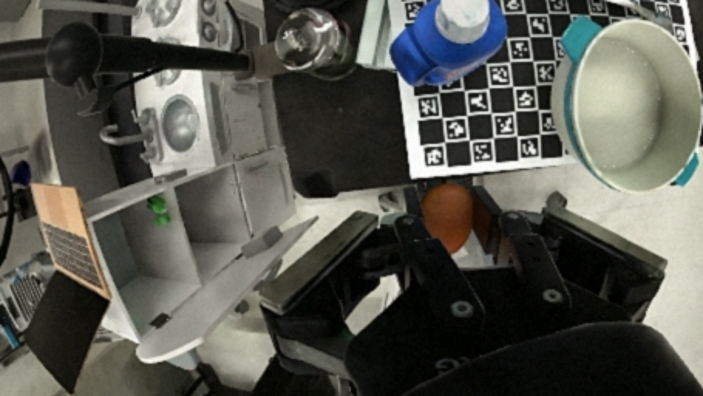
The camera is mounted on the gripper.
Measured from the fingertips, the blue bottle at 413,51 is 8.3 centimetres away.
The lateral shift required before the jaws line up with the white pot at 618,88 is 16.6 centimetres right.
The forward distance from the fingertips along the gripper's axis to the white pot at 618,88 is 6.5 centimetres.
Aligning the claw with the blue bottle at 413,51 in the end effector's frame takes 1.8 centimetres left and 8.1 centimetres up.
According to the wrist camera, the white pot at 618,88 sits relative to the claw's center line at 7.1 centimetres up.
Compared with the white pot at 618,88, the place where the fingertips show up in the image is lower.
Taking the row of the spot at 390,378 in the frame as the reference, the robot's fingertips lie above it.
